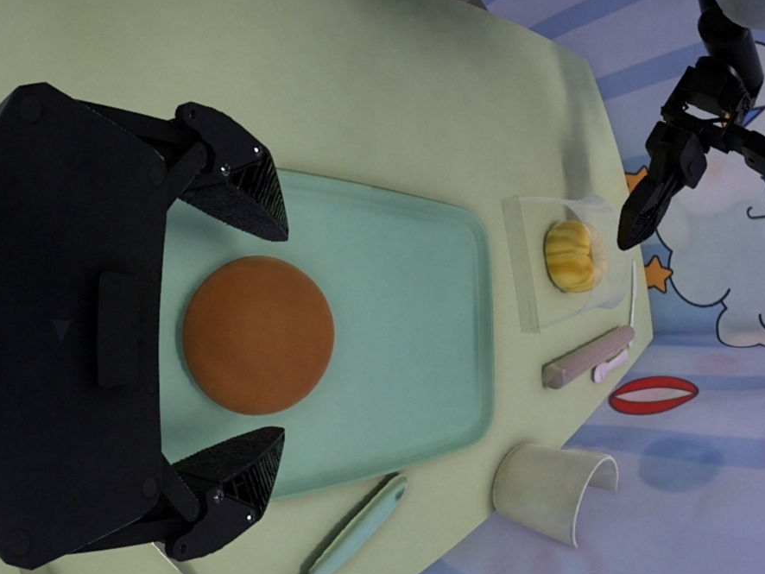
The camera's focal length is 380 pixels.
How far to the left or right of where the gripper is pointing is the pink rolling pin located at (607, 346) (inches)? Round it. Right by 12 inches
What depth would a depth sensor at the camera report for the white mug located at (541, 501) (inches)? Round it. ~13 inches
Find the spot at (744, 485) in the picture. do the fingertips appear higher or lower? Higher
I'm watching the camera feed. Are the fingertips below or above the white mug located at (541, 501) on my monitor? Above
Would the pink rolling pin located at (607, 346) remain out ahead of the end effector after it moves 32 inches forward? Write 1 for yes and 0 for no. 0
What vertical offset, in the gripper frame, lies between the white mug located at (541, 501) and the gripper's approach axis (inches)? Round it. Down by 6 inches
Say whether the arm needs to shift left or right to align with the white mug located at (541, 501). Right
